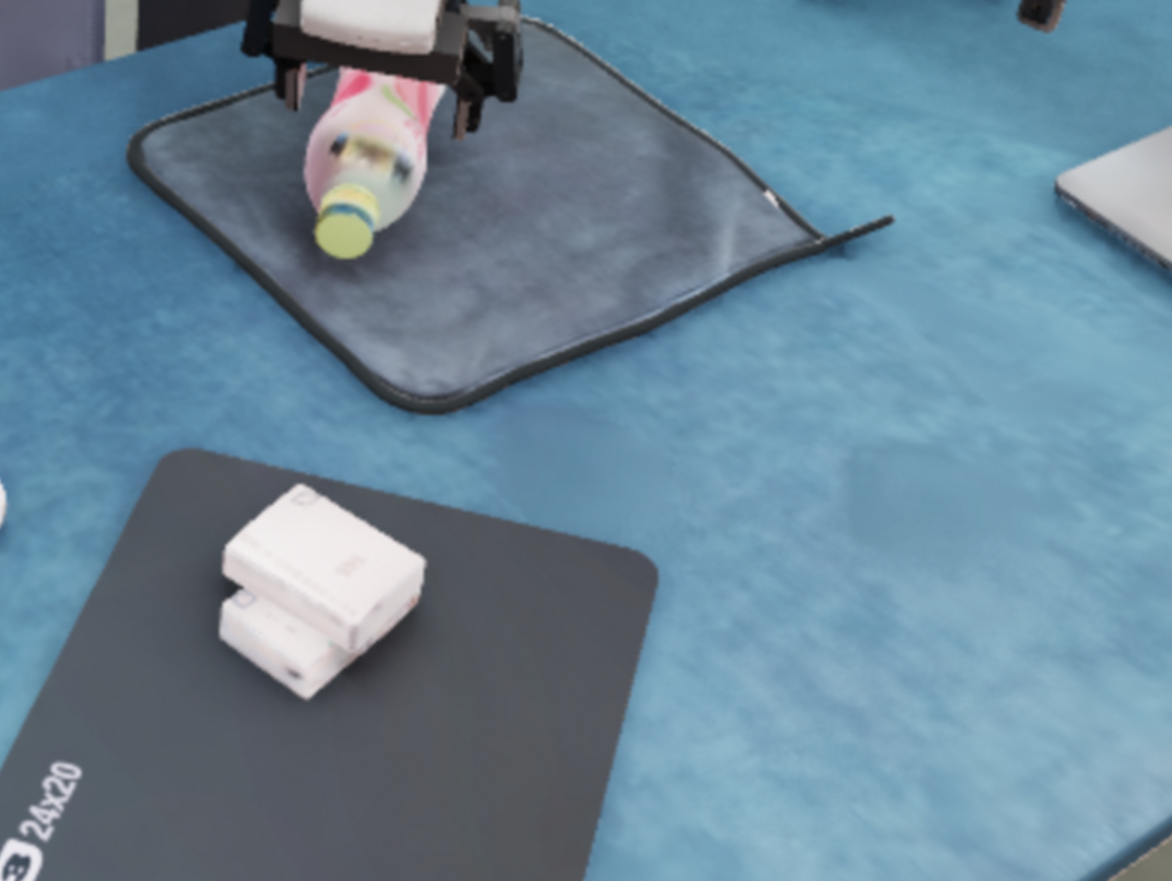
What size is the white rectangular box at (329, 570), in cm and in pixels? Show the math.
True size ≈ 7.5 cm
Edges: (253, 523), (396, 611)
Size in pixels = √((396 − 253)² + (611 − 523)²) = 168 px
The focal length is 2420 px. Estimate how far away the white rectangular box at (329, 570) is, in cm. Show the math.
Distance from the camera = focal length × true size / size in pixels = 2420 × 7.5 / 168 = 108.0 cm
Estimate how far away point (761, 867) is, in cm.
100.2
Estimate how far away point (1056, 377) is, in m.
1.297
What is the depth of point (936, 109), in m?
1.502
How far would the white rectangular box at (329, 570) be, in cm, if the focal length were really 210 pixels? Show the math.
Distance from the camera = focal length × true size / size in pixels = 210 × 7.5 / 168 = 9.4 cm
